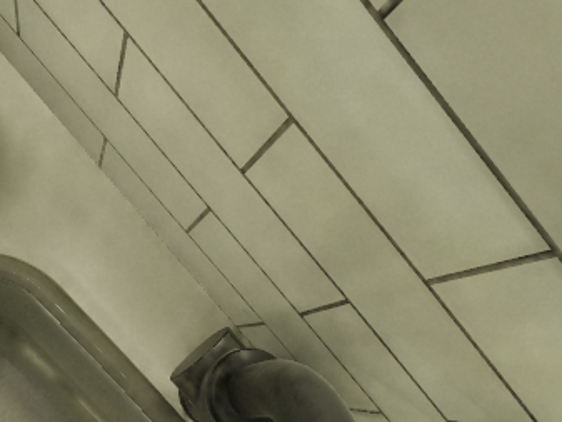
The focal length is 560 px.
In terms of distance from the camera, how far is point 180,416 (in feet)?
0.789

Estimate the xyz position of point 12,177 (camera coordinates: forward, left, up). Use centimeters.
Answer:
(24.4, 11.8, 1.3)

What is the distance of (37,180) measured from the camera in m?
0.248

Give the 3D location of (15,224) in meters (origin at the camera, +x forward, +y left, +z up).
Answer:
(0.239, 0.115, -0.007)

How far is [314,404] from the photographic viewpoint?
0.142 meters

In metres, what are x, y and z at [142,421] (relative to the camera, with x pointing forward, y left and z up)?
(0.239, 0.063, -0.095)

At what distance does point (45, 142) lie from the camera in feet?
0.832

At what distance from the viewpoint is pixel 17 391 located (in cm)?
27.1

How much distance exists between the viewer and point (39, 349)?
0.888 ft

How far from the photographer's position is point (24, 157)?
24.8 centimetres

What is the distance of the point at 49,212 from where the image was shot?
0.806ft

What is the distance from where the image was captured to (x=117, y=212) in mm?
257
